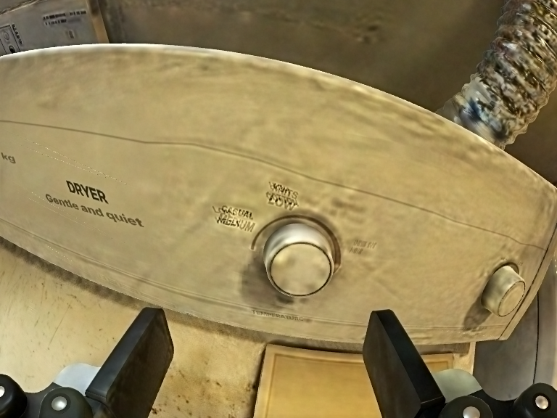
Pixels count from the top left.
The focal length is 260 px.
Is it the dryer control knob at (310,258) or the spot at pixel (458,284) that's closer to the camera? -> dryer control knob at (310,258)
Check whether the distance from the camera to the spot at pixel (358,255) is below 60 mm. -> No.
Who is nearer to the camera, the spot at pixel (407,148) or the spot at pixel (463,17)? -> spot at pixel (407,148)
In this photo, does the spot at pixel (245,239) lie less than 300 mm from the point the shot was taken from? -> Yes.
Depth to the spot at pixel (283,300), please. In mm, please. Digits only. -> 153
the depth at the spot at pixel (360,382) in mm? Digits only. -> 196
What distance is there between the dryer control knob at (310,258) and the spot at pixel (358,255) in mm? Digits only. -> 37
